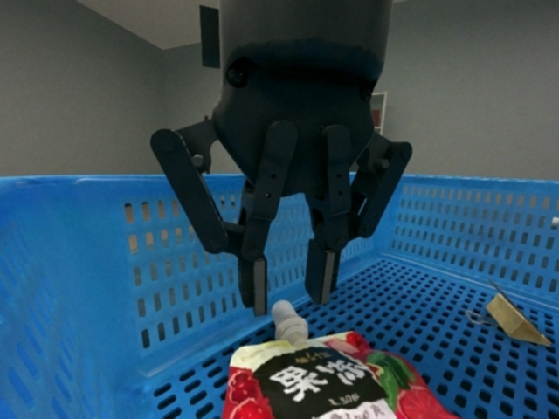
Prompt: Guess how far the gold binder clip at pixel (518, 324) is from the lens. Answer in a sentence.
Response: The depth at the gold binder clip at pixel (518, 324) is 145 millimeters.

Prompt: Find the depth of the point at (353, 375). Answer in a sentence.
Response: From the lens, the point at (353, 375) is about 97 millimeters away.

Prompt: Which object has the greater depth, the point at (169, 262) or the blue basket at pixel (73, 245)? Answer in a sentence.
Response: Checking the point at (169, 262) against the blue basket at pixel (73, 245), the farther from the camera turns out to be the point at (169, 262).

Prompt: Which is nearest the camera out of the point at (60, 285) and the point at (387, 274)? Answer in a sentence.
Response: For the point at (60, 285) versus the point at (387, 274), closer to the camera is the point at (60, 285).

Prompt: the point at (291, 3) vs the point at (58, 223), which is further away
Answer in a sentence.
Response: Between the point at (58, 223) and the point at (291, 3), the one that lies farther from the camera is the point at (58, 223).

Prompt: what is distance of the point at (265, 156) to the camera
Answer in a sentence.
Response: The z-distance from the camera to the point at (265, 156) is 97 millimeters.

